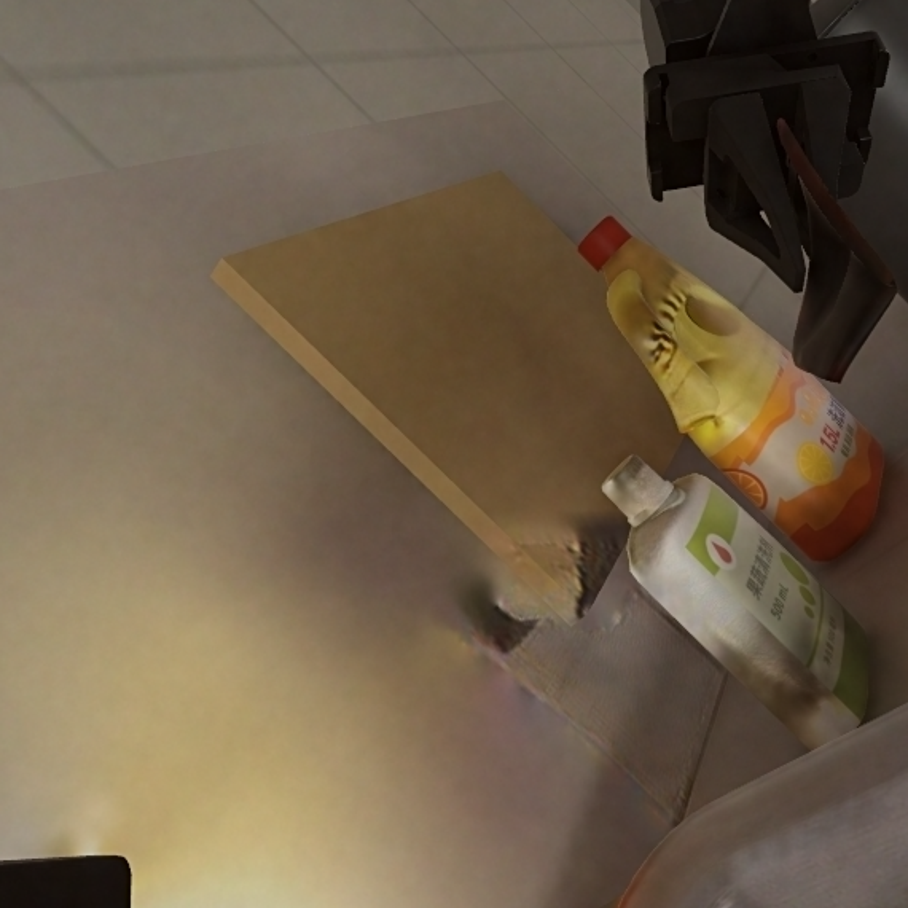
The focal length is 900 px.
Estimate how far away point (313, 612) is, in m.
0.43
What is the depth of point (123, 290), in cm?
48.4
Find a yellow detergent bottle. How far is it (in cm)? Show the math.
Pixel: (673, 328)
Opposite edges: (604, 264), (869, 525)
Apparent size = √((869 − 604)² + (525 − 264)²) = 372 px
Actual size ≈ 26.4 cm
Depth = focal length × actual size / apparent size = 900 × 26.4 / 372 = 63.9 cm
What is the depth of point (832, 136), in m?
0.35
